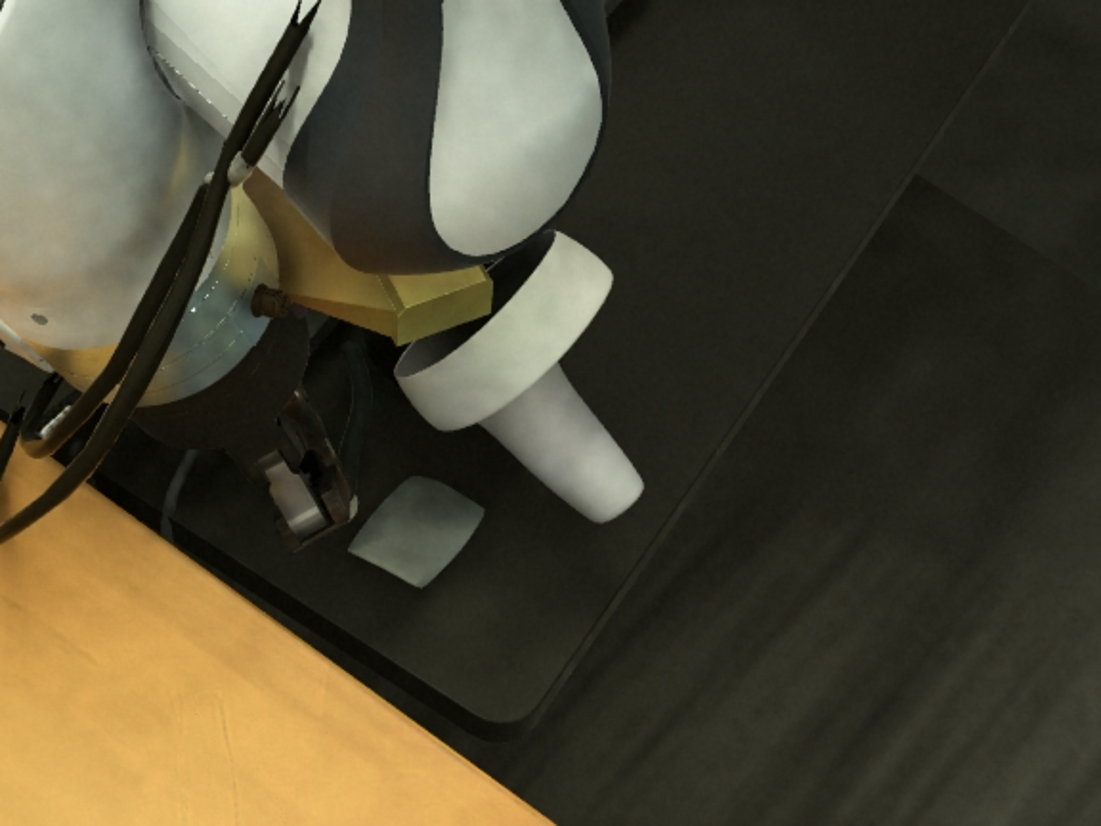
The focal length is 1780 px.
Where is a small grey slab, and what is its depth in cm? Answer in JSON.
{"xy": [417, 528], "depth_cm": 77.5}
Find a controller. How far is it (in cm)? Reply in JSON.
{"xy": [566, 283], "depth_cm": 66.1}
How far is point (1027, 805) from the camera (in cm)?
149.1
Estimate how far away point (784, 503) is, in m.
1.64
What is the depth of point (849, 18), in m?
0.98
